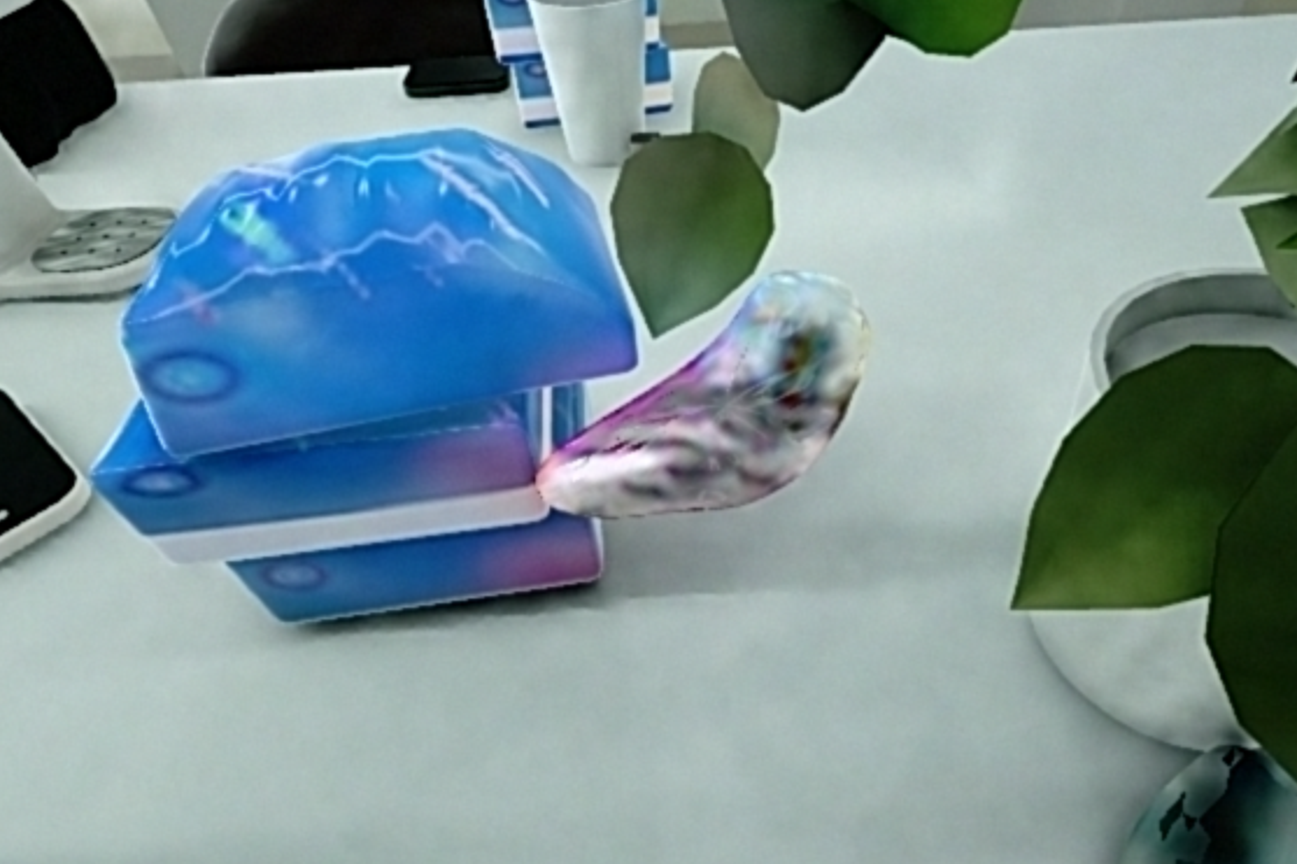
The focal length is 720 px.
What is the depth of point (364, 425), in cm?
23.2
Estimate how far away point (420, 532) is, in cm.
26.0
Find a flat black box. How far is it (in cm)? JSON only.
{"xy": [494, 78], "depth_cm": 69.2}
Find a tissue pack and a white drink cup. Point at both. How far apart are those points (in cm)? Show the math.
Tissue pack: pixel (338, 336), depth: about 20.2 cm
White drink cup: pixel (583, 33), depth: about 50.2 cm
Offset in the image plane: about 24.8 cm
Depth offset = 50.2 - 20.2 = 30.0 cm
Total distance = sqrt(offset in the image plane^2 + depth offset^2) = sqrt(24.8^2 + 30.0^2) = 38.9 cm
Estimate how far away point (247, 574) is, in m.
0.27
